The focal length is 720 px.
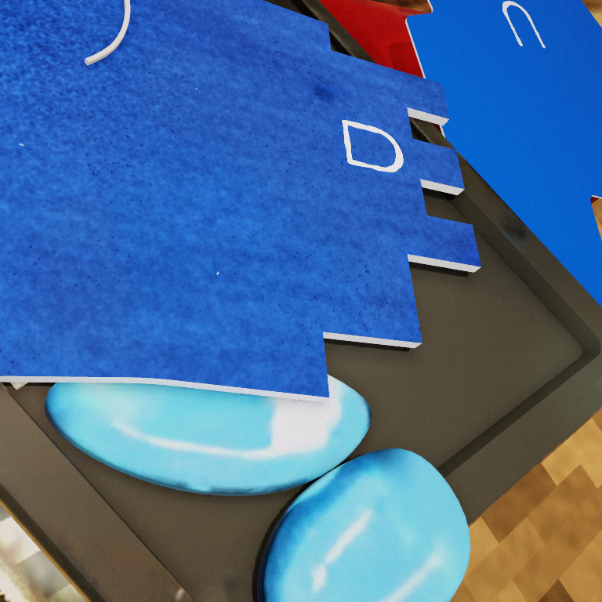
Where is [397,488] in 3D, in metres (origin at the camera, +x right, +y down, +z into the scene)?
(0.068, 0.133, 0.507)

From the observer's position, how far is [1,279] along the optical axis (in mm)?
449

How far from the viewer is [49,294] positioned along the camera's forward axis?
1.504 feet

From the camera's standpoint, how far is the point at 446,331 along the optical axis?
0.634 m

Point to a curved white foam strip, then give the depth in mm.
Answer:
[89,62], 548 mm

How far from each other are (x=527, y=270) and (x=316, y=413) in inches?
11.67

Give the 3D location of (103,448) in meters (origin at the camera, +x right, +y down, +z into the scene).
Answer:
(-0.123, 0.092, 0.446)

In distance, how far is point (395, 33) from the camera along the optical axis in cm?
96.8

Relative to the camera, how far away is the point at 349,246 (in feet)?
1.928

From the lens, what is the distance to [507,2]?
973 millimetres

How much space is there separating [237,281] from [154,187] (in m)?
0.092

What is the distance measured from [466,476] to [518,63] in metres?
0.595

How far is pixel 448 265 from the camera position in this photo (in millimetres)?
638

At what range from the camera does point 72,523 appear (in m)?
0.418

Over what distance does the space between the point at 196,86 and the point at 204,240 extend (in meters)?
0.146

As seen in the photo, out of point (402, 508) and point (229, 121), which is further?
point (229, 121)

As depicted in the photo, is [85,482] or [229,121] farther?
[229,121]

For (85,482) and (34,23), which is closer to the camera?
(85,482)
